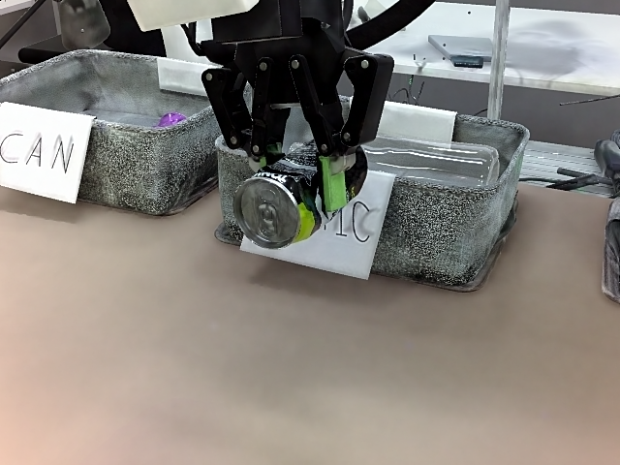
Prompt: What's the camera's distance to the white paper at pixel [40, 150]?
Response: About 81.0 cm

Prompt: What's the distance from my viewpoint to point [362, 237]?
Response: About 65.5 cm

Prompt: Figure out whether the black can at pixel [284, 219] or the grey rectangular slab at pixel [464, 44] is nearer the camera.
Response: The black can

